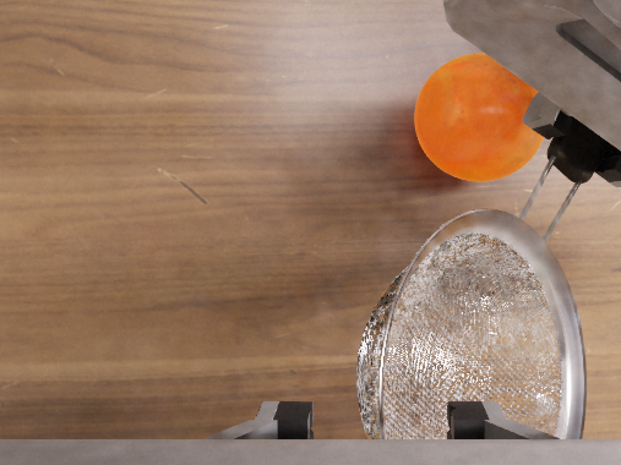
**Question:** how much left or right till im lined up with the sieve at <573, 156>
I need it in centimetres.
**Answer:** right 8.9 centimetres

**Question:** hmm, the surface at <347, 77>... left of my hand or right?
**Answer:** left

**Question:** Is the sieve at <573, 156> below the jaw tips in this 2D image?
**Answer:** no

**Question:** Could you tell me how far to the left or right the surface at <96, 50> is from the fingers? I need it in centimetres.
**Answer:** left 17.8 centimetres

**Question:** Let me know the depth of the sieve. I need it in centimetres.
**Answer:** approx. 29.4 centimetres

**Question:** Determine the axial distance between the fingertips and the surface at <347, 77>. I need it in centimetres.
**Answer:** approx. 24.8 centimetres

